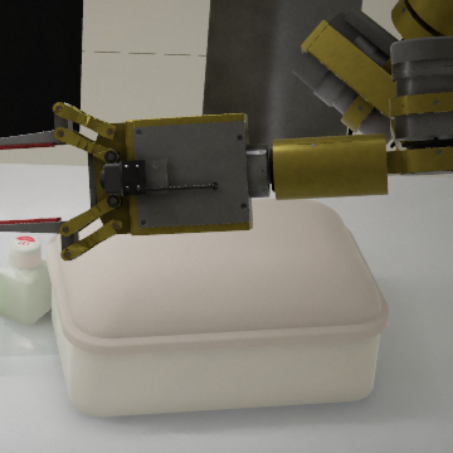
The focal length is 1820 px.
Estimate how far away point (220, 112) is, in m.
2.031
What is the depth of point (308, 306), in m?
1.568
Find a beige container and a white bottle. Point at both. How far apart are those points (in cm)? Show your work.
Beige container: at (327, 361), depth ≈ 159.2 cm
White bottle: at (19, 306), depth ≈ 171.0 cm
Gap across the image ≈ 27.5 cm
Depth gap = 171.0 - 159.2 = 11.8 cm
Total distance = sqrt(gap across the image^2 + depth gap^2) = sqrt(27.5^2 + 11.8^2) = 29.9 cm
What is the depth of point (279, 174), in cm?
140.9
